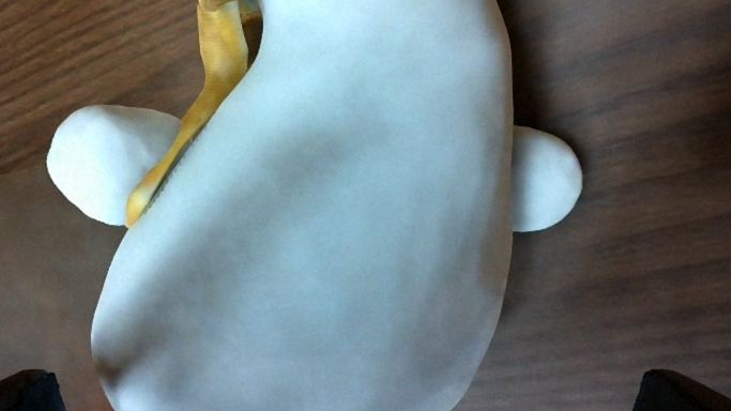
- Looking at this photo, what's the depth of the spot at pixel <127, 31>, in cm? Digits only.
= 16.9
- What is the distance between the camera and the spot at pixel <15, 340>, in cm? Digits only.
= 13.6
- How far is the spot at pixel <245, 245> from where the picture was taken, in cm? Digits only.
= 8.6
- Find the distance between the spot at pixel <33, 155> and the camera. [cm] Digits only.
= 19.6
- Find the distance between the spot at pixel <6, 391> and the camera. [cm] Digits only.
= 8.1
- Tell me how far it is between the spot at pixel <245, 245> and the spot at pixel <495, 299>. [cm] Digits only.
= 4.6
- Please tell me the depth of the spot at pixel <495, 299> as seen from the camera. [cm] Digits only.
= 10.6
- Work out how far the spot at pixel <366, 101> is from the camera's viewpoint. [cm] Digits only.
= 9.4
